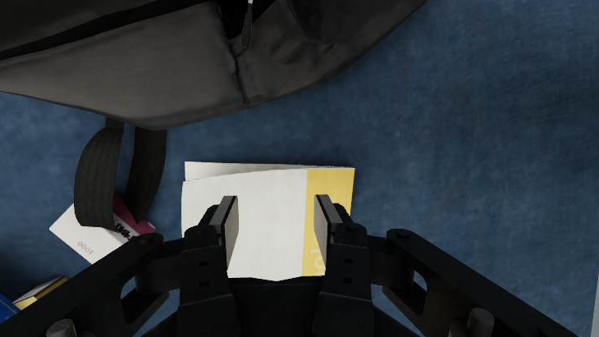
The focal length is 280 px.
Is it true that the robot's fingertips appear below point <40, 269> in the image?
no

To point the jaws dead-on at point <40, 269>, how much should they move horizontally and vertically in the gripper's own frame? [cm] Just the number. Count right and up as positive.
[-22.5, -10.0]

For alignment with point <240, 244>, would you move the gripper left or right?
left

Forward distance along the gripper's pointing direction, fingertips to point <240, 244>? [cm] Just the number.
7.4

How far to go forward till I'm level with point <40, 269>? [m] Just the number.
0.103

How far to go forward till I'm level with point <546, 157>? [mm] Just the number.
110

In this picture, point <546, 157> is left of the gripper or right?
right

